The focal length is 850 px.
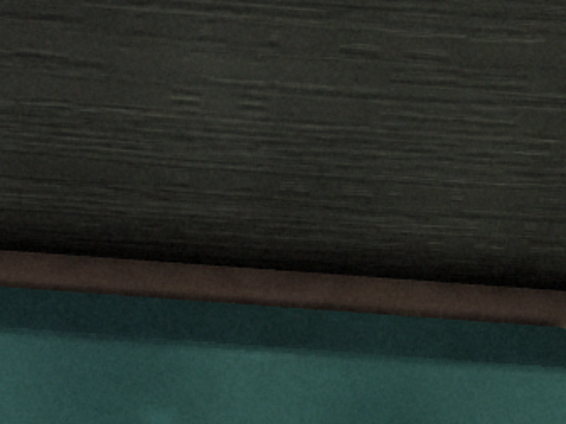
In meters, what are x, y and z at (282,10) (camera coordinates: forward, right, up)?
(0.215, 0.000, 0.051)

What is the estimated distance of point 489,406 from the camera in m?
0.25

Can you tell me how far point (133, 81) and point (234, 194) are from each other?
0.04 meters

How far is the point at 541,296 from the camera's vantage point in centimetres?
26.7

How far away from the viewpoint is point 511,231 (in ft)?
0.85

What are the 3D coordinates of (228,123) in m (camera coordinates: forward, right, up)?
(0.232, -0.015, 0.024)

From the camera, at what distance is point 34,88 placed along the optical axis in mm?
220

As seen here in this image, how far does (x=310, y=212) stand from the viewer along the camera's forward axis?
0.824ft

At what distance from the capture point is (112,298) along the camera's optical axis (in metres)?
0.24

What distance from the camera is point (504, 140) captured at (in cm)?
24.2

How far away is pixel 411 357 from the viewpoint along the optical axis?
237mm

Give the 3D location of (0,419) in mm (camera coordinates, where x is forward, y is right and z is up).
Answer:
(238, -80, -59)

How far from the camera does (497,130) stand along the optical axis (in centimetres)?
24.0

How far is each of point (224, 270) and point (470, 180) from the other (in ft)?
0.24
